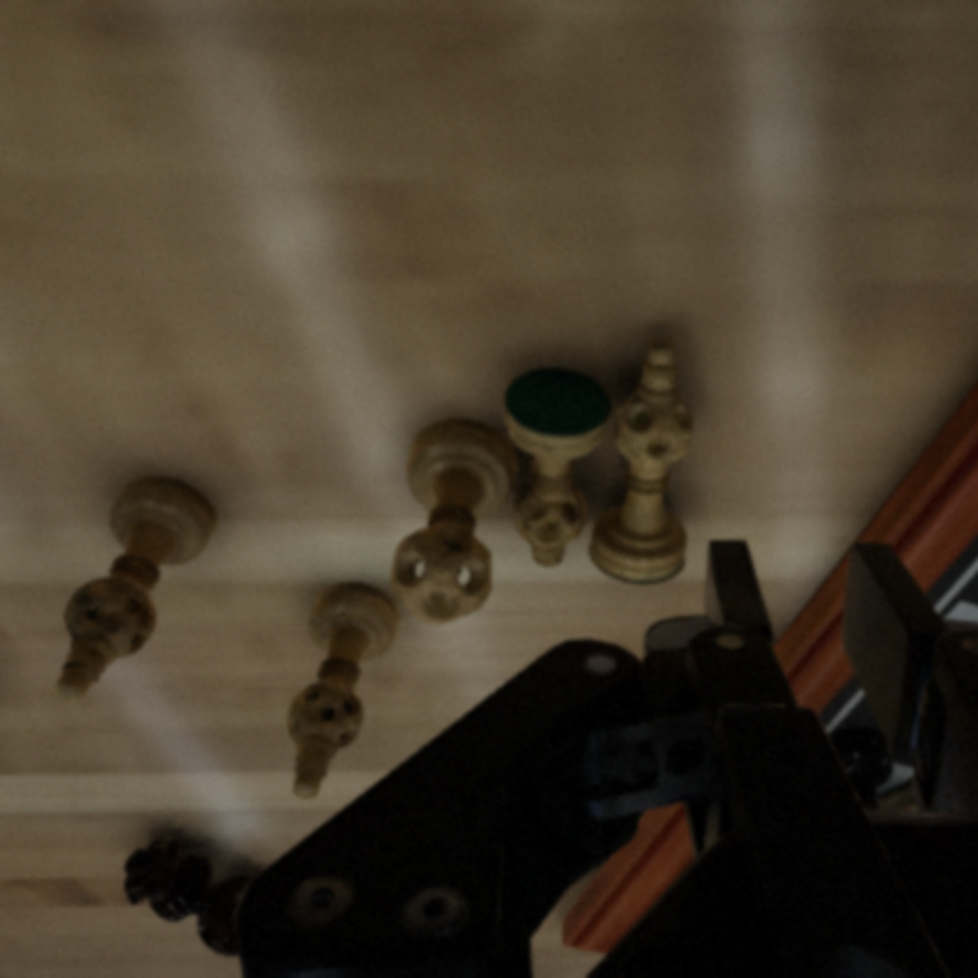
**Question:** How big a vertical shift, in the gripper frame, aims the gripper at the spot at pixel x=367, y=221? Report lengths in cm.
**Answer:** 6.1 centimeters up

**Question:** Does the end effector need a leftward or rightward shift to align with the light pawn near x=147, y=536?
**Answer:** left

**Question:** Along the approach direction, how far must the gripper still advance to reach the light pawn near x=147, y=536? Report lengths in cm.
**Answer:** 7.8 centimeters

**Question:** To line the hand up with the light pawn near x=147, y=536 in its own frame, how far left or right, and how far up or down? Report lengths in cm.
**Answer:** 16.7 centimeters to the left, then 2.5 centimeters down

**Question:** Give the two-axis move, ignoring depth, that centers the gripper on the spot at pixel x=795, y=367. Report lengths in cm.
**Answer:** 1.5 centimeters to the right, then 2.1 centimeters up

